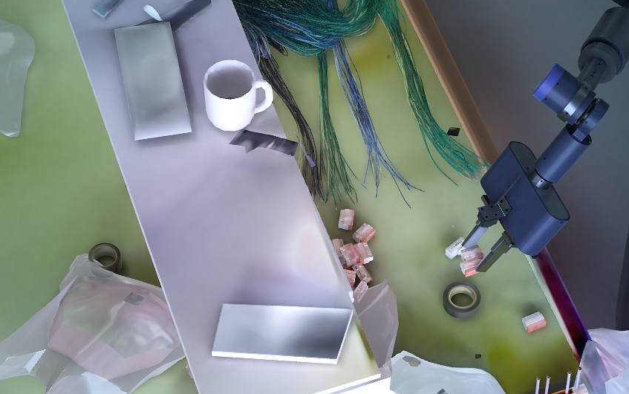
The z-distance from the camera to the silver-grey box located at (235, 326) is 3.59 m.
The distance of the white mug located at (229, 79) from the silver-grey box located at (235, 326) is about 0.41 m.
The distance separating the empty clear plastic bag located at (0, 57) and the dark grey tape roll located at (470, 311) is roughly 0.90 m.
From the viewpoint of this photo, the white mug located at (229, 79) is 3.80 m away.
